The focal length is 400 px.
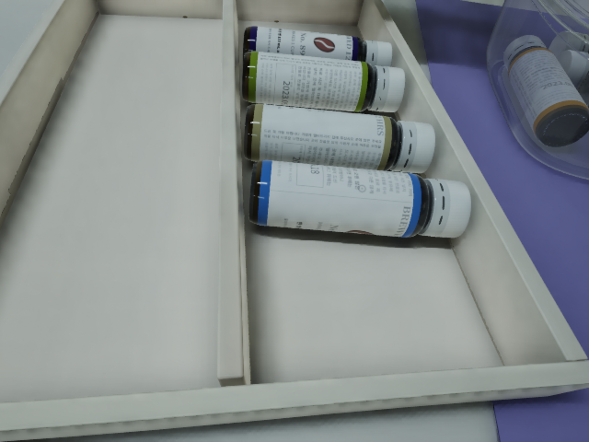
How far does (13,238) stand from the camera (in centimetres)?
13.7

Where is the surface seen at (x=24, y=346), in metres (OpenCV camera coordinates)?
(-0.078, 0.036, 0.114)

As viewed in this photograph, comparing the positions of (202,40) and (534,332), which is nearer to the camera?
(534,332)

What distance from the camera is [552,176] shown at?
191 millimetres

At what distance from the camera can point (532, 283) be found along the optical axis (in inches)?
4.61

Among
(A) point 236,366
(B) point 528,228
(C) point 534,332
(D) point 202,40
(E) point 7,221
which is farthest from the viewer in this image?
(D) point 202,40

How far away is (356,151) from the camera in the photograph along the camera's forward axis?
0.527 feet

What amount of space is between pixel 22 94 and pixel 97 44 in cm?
8.3

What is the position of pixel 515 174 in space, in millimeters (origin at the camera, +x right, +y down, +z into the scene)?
(104, -22, 189)

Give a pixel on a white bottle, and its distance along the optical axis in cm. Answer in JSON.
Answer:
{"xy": [391, 203], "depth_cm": 13.7}

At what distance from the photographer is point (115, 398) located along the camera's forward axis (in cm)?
8.4

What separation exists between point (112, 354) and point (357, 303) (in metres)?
0.078

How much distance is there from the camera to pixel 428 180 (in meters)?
0.146

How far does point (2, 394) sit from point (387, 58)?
0.209m

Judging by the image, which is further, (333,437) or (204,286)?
(204,286)

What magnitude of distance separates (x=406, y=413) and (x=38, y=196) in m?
0.150

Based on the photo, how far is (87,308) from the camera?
124mm

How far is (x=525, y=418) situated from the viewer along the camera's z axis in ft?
0.386
